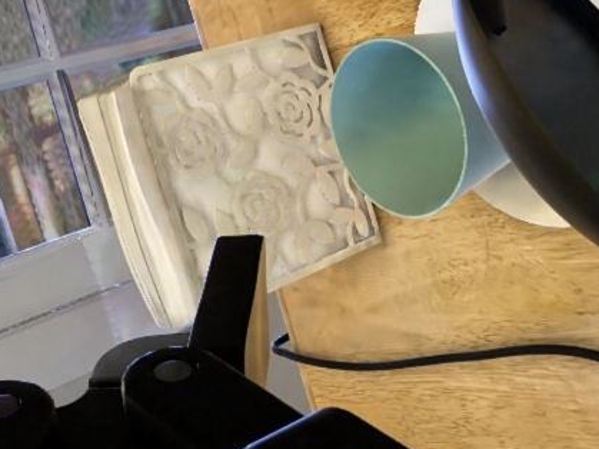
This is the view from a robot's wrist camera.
From the lens, the white napkin holder seen at x=322, y=232 is about 0.68 m away.
In camera coordinates, pixel x=389, y=222 has a depth of 0.70 m.
The camera sees pixel x=549, y=258 at a depth of 0.61 m.
Between the white napkin holder seen at x=322, y=232 and pixel x=595, y=9, the distance is 0.38 m.
The camera sees pixel x=113, y=143 at a depth of 0.60 m.
